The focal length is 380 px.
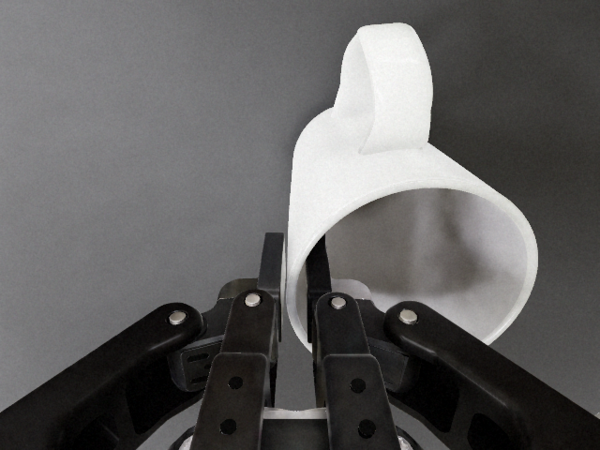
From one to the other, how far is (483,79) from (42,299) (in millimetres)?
336

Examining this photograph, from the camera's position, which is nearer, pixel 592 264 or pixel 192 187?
pixel 192 187

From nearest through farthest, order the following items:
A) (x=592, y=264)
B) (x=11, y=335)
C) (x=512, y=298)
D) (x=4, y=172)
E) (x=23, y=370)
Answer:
(x=512, y=298) → (x=4, y=172) → (x=592, y=264) → (x=11, y=335) → (x=23, y=370)

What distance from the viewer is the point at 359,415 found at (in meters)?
0.07

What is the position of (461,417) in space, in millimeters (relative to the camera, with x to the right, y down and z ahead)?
(37, 44, 87)

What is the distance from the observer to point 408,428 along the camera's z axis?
0.38 m

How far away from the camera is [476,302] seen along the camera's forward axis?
149 millimetres

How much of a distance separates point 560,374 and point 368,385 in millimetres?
359

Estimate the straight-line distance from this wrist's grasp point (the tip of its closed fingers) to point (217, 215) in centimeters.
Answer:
12.0

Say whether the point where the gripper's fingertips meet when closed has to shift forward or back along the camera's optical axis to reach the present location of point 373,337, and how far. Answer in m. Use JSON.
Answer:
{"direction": "back", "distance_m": 0.050}

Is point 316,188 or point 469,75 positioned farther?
point 469,75

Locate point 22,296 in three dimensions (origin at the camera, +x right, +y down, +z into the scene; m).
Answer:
(-0.208, 0.054, 0.285)

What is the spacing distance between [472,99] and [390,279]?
4.66 inches

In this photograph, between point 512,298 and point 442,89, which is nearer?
point 512,298

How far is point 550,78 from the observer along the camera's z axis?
0.707ft

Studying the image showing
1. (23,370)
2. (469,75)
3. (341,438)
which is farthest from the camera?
(23,370)

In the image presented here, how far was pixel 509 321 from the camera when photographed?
13.4 cm

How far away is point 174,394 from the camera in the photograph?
0.10m

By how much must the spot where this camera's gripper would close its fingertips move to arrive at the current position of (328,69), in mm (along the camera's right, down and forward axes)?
(18, -98, 63)

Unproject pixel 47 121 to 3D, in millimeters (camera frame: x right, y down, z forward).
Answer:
(-147, -60, 222)

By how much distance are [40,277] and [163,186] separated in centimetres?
12.4

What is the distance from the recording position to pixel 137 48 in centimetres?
20.4

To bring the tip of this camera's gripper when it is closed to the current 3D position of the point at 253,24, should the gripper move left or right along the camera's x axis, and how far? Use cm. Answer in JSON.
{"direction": "left", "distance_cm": 2.2}

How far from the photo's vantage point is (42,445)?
67 mm

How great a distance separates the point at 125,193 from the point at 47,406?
0.19 metres

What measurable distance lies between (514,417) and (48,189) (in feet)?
0.89

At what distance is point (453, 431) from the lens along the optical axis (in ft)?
0.30
